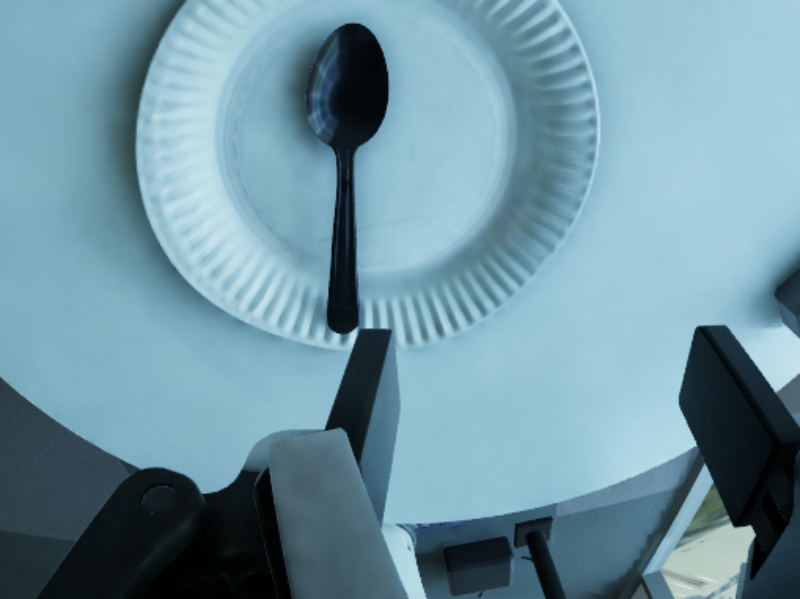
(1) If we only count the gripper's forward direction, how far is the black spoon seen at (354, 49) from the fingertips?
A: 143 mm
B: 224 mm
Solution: A
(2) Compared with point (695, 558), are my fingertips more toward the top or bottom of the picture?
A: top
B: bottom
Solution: A
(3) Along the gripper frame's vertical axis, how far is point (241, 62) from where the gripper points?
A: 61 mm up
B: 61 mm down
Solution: A
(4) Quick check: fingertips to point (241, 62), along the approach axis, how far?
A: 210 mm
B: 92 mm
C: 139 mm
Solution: C
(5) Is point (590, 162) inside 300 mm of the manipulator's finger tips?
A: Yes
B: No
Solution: A
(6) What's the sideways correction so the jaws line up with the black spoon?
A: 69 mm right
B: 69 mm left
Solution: B
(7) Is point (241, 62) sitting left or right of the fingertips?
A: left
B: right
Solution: A
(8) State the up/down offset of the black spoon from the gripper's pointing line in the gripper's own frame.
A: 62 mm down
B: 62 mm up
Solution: B
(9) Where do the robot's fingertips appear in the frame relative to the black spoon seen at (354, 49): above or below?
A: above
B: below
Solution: B
